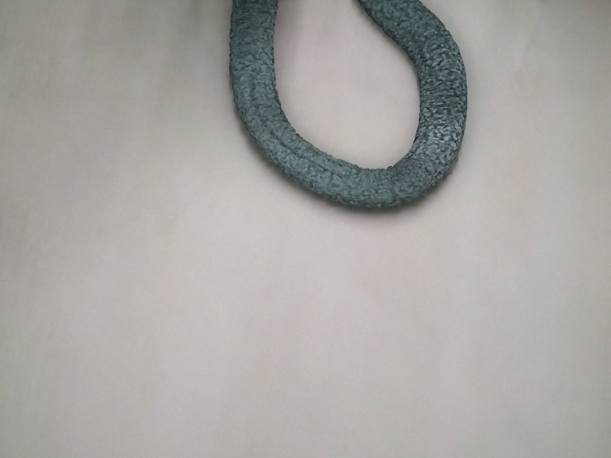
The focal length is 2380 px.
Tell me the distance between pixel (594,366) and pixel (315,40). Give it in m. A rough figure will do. approx 0.3 meters
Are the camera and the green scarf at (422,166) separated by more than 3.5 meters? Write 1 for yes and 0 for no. 0
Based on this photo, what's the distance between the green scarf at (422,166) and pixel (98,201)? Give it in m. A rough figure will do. Looks like 0.2 meters.
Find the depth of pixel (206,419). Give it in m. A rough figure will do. Close to 1.5 meters.
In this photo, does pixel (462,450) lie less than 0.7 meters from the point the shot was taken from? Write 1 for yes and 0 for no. 0
